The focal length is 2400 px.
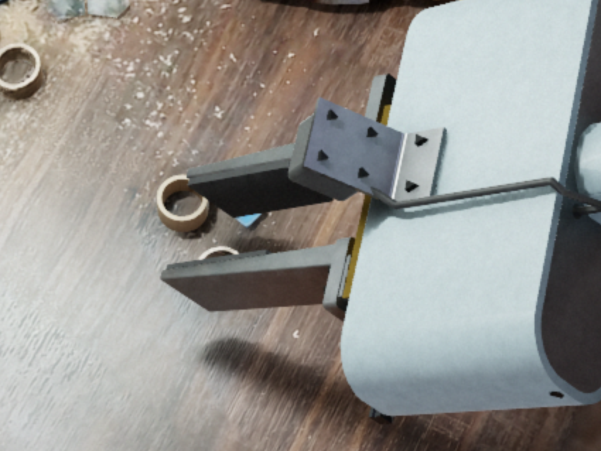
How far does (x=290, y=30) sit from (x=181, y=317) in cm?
13.7

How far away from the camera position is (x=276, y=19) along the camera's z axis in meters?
1.00

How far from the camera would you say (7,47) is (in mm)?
980

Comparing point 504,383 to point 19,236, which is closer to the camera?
point 504,383

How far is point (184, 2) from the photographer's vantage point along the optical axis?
1004mm

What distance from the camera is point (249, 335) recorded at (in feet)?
3.09

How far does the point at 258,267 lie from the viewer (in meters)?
0.87

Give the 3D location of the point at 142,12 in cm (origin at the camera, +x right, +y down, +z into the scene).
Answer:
(-6.6, -8.9, 100.2)

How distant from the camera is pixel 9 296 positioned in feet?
3.11

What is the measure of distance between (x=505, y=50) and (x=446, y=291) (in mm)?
93

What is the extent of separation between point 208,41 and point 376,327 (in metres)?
0.23

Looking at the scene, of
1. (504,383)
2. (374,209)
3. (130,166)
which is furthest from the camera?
(130,166)

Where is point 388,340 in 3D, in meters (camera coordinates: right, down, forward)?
(0.029, 0.038, 0.803)

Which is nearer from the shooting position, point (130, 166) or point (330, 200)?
point (330, 200)

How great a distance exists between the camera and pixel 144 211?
96.4 cm

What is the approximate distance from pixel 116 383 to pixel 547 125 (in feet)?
0.74

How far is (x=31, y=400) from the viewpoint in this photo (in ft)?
3.05

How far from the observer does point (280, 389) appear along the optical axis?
3.061ft

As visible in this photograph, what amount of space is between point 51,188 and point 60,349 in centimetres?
7.0

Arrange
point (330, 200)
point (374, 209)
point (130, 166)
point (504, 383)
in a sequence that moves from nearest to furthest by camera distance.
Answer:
1. point (504, 383)
2. point (374, 209)
3. point (330, 200)
4. point (130, 166)

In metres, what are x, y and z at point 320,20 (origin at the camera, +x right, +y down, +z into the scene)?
(0.008, -0.086, 1.002)

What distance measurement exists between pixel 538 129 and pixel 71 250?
234 millimetres

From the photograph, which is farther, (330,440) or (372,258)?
(330,440)
